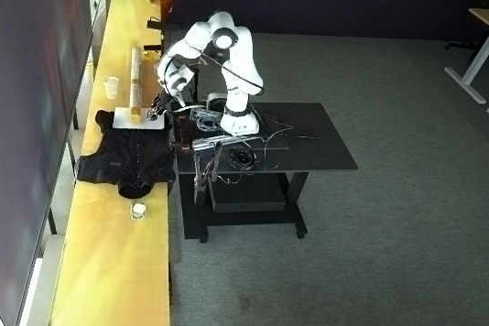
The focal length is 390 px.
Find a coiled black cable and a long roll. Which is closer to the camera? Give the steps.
Coiled black cable: at (244, 165), depth ≈ 206.7 cm
Long roll: at (134, 110), depth ≈ 232.8 cm
Depths: 206.7 < 232.8
Answer: coiled black cable
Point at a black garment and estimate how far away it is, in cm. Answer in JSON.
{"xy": [133, 168], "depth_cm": 204.8}
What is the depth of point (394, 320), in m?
2.272
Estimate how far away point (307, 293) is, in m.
2.357
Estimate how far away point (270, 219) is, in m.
2.624
